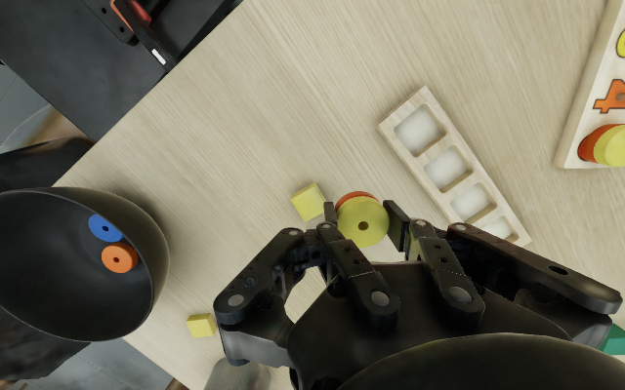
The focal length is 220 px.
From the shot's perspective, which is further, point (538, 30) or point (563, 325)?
point (538, 30)

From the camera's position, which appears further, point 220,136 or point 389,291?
point 220,136

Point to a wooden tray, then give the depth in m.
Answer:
(446, 174), 0.235 m

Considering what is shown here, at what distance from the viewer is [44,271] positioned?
0.251 m

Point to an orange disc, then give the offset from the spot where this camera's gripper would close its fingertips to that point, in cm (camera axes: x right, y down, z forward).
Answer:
[127,255], offset (-25.2, 5.9, 9.0)

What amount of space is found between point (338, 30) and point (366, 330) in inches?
9.07

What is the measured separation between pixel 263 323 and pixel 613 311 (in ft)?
0.373

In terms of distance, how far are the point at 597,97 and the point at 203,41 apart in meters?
0.363

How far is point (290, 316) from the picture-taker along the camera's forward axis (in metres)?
0.307

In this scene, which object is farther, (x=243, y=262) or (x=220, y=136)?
(x=243, y=262)

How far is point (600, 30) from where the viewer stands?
194 mm

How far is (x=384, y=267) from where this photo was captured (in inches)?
3.66

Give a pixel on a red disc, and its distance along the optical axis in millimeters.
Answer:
[358,194], 155 millimeters

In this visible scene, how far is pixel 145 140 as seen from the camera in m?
0.233

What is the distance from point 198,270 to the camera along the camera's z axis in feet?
0.933

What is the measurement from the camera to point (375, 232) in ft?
0.499

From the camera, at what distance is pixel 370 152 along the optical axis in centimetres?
23.3

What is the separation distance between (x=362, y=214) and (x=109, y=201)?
231 mm

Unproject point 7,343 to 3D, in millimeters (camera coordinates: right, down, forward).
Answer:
(-550, 268, 399)

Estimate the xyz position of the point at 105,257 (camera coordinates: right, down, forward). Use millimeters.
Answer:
(-245, 75, 262)
